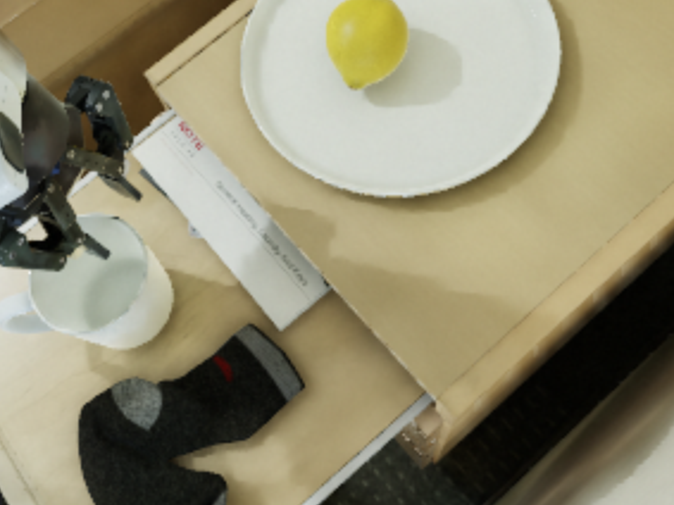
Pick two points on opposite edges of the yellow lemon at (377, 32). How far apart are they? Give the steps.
Actual size ≈ 6.6 cm
Edges: (329, 56), (404, 19)
Apparent size = √((404 − 329)² + (56 − 19)²) = 84 px
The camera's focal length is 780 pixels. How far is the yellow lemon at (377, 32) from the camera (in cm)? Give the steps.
Distance from the camera = focal length × actual size ÷ apparent size = 780 × 6.6 ÷ 84 = 61.3 cm
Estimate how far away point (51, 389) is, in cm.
64.3
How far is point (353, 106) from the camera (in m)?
0.652
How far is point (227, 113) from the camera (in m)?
0.677
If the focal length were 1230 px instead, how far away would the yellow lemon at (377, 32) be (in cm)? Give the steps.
Distance from the camera = focal length × actual size ÷ apparent size = 1230 × 6.6 ÷ 84 = 96.6 cm
